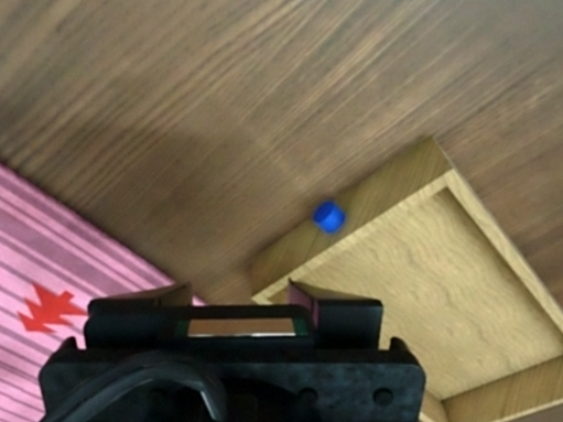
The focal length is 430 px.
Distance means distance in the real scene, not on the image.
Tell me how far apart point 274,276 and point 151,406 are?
0.20 m

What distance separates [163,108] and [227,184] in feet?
0.22

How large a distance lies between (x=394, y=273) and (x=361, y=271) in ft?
0.09

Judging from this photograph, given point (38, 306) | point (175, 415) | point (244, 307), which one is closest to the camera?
point (175, 415)

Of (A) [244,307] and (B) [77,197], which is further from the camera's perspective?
(B) [77,197]

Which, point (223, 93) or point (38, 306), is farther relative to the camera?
point (38, 306)

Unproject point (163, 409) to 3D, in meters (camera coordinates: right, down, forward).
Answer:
(-0.030, 0.051, 0.104)

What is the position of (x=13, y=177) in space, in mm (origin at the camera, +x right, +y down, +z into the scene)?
(-187, -23, 288)

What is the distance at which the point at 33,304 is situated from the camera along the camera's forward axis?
1.193ft

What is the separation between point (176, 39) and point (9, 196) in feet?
0.56

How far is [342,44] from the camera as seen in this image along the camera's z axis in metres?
0.25

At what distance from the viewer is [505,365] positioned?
1.421 ft

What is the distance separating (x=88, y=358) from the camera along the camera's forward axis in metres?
0.11

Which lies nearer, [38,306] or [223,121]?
[223,121]

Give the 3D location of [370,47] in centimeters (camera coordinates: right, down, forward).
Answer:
(4.9, -9.1, 25.4)

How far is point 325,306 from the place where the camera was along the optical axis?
135mm

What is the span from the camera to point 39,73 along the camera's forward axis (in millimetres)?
253

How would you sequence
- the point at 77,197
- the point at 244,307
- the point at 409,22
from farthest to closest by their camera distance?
1. the point at 77,197
2. the point at 409,22
3. the point at 244,307

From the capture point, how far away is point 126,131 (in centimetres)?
27.7

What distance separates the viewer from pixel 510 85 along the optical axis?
0.887 ft

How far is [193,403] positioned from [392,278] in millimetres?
280

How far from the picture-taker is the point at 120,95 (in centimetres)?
26.3

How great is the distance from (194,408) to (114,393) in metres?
0.03
